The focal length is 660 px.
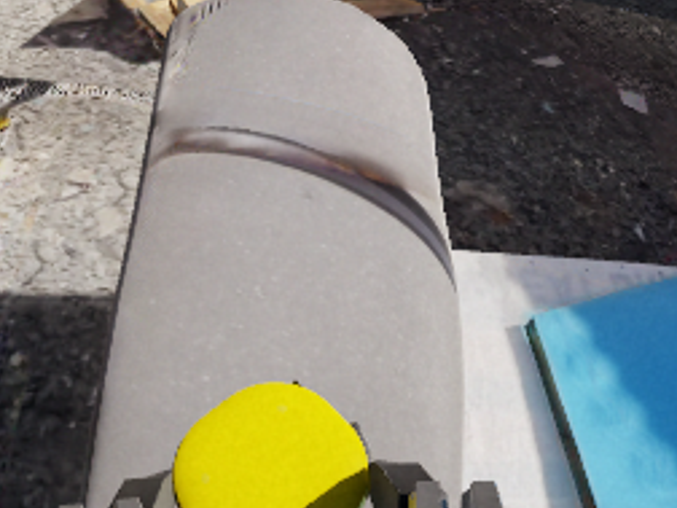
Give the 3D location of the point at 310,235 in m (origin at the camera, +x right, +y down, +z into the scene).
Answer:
(-0.020, -0.013, 0.461)

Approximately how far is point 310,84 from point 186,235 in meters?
0.18

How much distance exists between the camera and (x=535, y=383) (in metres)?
0.83

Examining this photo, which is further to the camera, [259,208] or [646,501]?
[646,501]

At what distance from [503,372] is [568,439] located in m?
0.12

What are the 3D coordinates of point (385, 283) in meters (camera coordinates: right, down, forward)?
(0.033, 0.020, 0.457)

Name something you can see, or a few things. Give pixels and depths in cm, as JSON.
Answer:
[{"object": "yellow tape measure", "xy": [248, 487], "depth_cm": 19.4}]

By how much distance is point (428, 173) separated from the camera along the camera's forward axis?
589 millimetres

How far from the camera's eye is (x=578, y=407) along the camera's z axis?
0.77 meters

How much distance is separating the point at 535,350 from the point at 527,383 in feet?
0.14

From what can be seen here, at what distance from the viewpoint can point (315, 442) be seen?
0.20m

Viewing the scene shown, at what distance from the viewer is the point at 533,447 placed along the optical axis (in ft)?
2.55

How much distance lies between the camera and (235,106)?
52.4 centimetres

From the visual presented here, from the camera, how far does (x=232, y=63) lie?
555 millimetres

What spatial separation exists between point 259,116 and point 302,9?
0.16m

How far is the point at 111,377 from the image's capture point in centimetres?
41.6

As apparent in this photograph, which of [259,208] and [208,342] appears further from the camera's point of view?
[259,208]

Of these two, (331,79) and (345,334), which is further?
(331,79)
